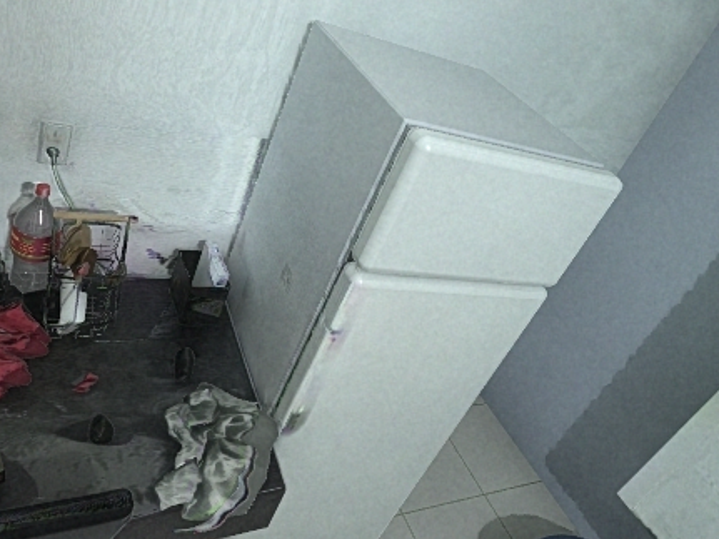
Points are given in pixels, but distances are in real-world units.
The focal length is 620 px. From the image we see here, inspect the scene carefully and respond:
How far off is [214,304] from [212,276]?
89 millimetres

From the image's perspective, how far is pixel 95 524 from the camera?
1.092 meters

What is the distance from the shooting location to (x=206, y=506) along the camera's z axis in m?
1.396

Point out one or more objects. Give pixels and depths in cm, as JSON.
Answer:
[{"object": "black box", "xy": [184, 297], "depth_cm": 181.3}, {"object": "crumpled red cloth", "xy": [4, 334], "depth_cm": 151.7}, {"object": "brown bag", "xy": [75, 252], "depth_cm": 154.3}, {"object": "grey green cloth", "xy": [229, 463], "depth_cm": 145.2}, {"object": "clear plastic bottle", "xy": [40, 214], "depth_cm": 155.5}]

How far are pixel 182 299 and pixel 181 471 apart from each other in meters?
0.561

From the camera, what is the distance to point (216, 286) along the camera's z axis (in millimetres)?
1809

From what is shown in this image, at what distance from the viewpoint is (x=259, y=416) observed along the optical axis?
156.0cm

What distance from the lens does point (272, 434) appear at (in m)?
1.568

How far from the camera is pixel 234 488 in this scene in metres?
1.432

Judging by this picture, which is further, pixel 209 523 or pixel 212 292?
pixel 212 292

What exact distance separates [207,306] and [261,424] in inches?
17.74

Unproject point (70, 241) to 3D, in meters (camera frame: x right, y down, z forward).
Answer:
(-0.743, -0.073, 1.552)

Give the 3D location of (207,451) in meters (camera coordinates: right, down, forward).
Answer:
(-0.365, 0.425, 1.476)

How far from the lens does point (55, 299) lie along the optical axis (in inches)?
64.96

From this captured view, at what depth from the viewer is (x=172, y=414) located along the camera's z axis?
4.917ft

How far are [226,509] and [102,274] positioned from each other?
723 millimetres

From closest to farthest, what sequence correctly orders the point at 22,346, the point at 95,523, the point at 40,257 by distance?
the point at 95,523
the point at 22,346
the point at 40,257

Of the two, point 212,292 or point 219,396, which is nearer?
point 219,396
